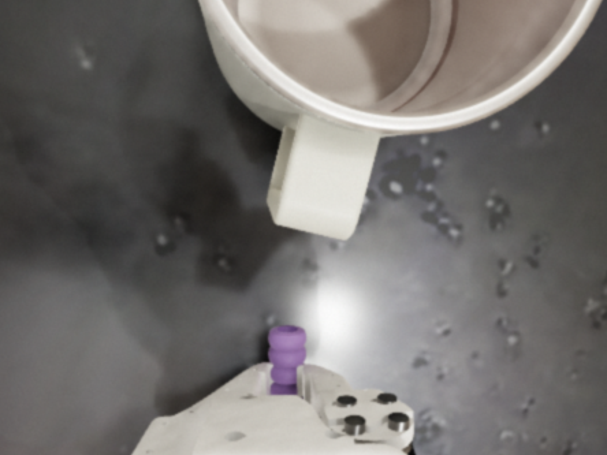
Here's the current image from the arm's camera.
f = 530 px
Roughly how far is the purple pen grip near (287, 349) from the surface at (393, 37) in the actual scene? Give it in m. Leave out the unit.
0.118
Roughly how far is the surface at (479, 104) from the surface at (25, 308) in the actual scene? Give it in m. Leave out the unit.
0.176
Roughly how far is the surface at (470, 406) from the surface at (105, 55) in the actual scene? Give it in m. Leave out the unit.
0.200
